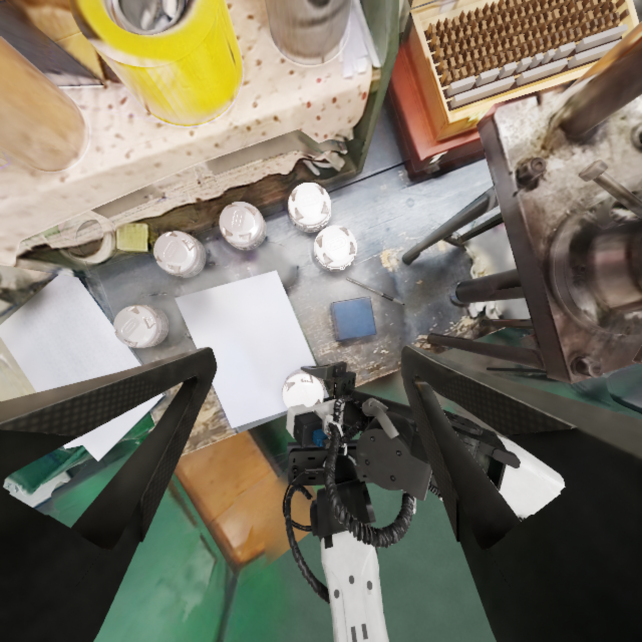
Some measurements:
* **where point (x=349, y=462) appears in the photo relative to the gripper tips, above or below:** below
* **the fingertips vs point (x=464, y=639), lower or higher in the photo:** higher
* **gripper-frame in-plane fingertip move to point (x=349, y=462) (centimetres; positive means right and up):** 6.0, -34.0
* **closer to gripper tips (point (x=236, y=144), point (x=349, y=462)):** point (x=236, y=144)
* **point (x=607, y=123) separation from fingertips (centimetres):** 33.4
